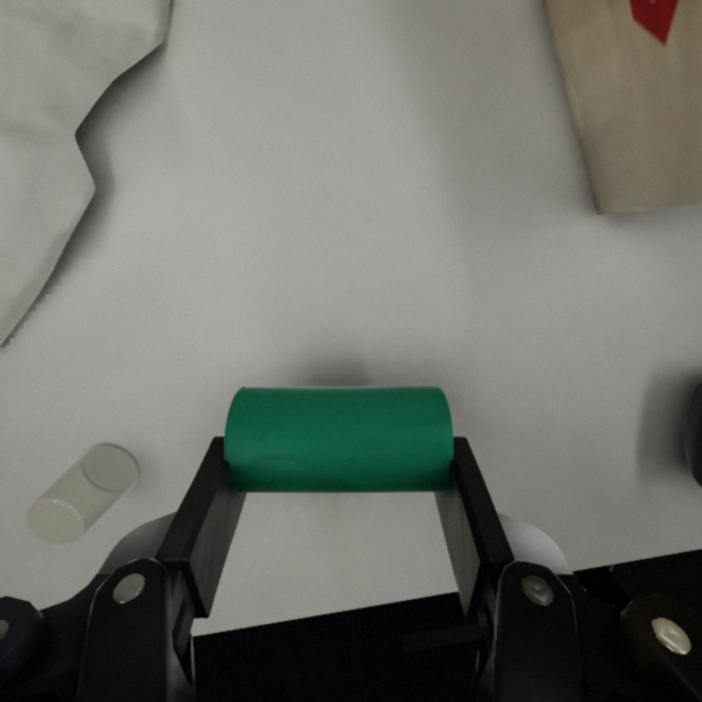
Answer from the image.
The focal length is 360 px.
is the spot at <455, 101> more distant from the lens than the green block seen at <308, 420>
True or false?
true
Which is closer to where the photo was taken from, the spot at <211, 505> or the translucent cylinder seen at <72, 507>?
the spot at <211, 505>
What's the camera's distance to the spot at <578, 123>? A rough figure will do.
5 inches
The spot at <489, 169> — depth? A rough figure will do.
5 inches
Determine whether the spot at <97, 217> or the spot at <340, 453> is closer to the camera.
the spot at <340, 453>
Find the distance between the spot at <255, 167> and the camera. A rough figure will do.
5 inches
How far is the spot at <97, 217> away from the translucent cylinder seen at <72, 507>? A rough figure will do.
4 inches
